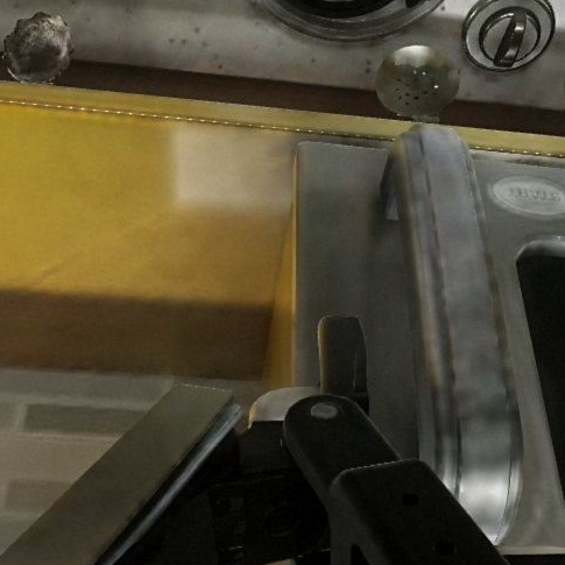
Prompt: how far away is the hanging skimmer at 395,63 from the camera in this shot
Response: 452 mm

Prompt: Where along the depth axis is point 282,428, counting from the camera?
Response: 128 mm

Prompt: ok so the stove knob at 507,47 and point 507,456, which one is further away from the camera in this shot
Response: The stove knob at 507,47

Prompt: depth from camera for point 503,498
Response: 151 mm

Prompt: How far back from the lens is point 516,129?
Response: 526 mm

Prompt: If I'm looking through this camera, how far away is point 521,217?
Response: 238 mm

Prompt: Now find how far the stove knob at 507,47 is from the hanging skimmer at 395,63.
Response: 80 mm

